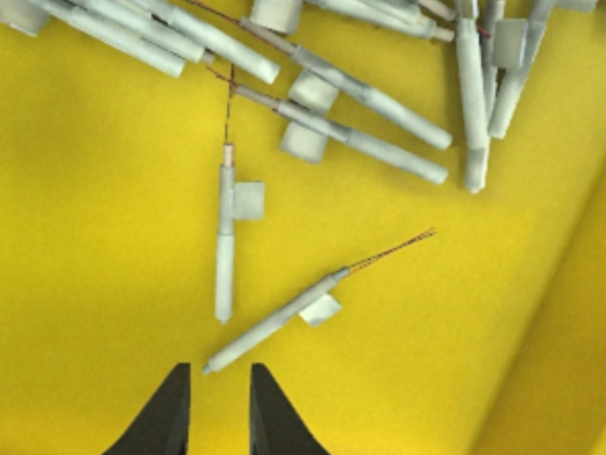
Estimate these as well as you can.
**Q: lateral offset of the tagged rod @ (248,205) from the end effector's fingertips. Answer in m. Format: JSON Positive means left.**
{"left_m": -0.007}

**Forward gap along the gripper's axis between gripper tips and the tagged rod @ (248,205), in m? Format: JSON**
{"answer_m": 0.034}

